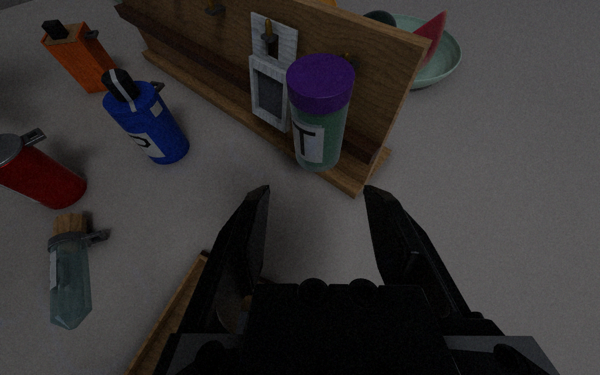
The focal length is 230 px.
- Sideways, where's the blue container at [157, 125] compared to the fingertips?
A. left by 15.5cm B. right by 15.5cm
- A. left by 15.5cm
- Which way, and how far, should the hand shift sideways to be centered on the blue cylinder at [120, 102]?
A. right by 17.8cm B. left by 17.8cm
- B. left by 17.8cm
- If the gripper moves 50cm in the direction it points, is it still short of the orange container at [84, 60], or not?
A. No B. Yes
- A. No
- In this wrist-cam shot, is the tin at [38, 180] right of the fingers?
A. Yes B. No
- B. No
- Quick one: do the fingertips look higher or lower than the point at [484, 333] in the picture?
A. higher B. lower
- A. higher
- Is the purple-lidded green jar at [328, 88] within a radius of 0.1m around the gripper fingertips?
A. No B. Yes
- B. Yes
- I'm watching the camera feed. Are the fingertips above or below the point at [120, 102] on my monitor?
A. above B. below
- B. below
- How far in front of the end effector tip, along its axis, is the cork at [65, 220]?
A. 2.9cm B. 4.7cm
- B. 4.7cm
